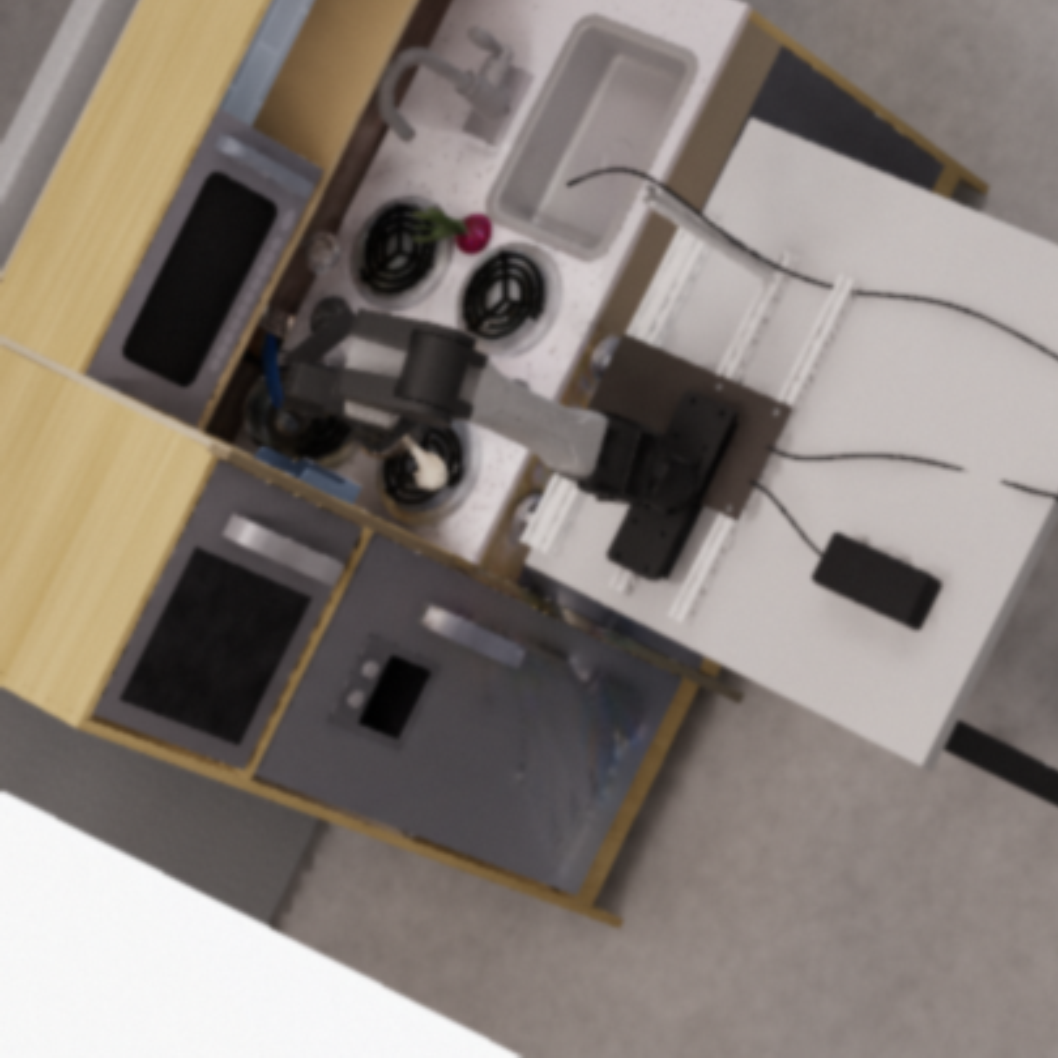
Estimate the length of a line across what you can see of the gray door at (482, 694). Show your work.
True size ≈ 28.7 cm
Edges: (416, 835), (526, 603)
Size in pixels = √((526 - 416)² + (835 - 603)²) = 257 px
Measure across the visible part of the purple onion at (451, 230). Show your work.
True size ≈ 8.6 cm
Edges: (415, 225), (490, 237)
Size in pixels = √((490 - 415)² + (237 - 225)²) = 76 px
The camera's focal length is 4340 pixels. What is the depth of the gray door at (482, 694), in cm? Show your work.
Distance = focal length × true size / size in pixels = 4340 × 28.7 / 257 = 484.7 cm
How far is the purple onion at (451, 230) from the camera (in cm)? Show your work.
Distance = focal length × true size / size in pixels = 4340 × 8.6 / 76 = 491.1 cm
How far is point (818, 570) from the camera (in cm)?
443.3
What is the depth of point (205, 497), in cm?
438.7
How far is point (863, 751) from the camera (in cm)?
514.1
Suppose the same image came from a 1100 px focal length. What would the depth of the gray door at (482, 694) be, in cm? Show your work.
Distance = focal length × true size / size in pixels = 1100 × 28.7 / 257 = 122.8 cm
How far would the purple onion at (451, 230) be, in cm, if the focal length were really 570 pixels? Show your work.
Distance = focal length × true size / size in pixels = 570 × 8.6 / 76 = 64.5 cm
